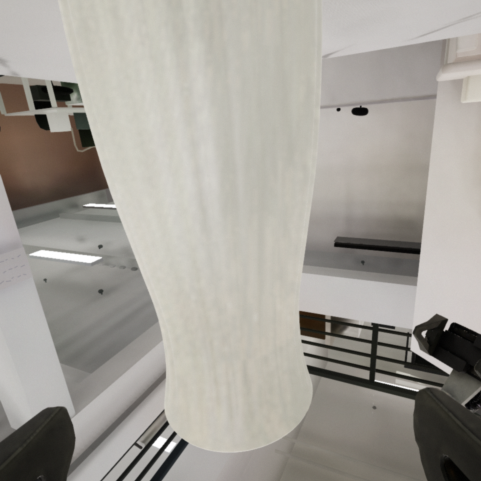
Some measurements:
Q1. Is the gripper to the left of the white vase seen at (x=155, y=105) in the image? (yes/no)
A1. No

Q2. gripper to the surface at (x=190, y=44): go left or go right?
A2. Left

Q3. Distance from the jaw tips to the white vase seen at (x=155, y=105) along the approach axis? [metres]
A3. 0.047m

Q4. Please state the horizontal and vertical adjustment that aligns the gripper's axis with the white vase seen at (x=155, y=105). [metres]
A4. 0.025m to the left, then 0.073m up

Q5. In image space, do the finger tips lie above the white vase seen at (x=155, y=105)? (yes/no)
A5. No

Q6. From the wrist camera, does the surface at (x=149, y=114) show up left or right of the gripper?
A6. Left

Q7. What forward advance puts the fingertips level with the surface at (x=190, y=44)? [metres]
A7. 0.046m

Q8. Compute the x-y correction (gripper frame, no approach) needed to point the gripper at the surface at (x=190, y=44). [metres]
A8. 0.013m to the left, then 0.088m up

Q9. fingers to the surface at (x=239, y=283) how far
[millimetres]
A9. 46mm

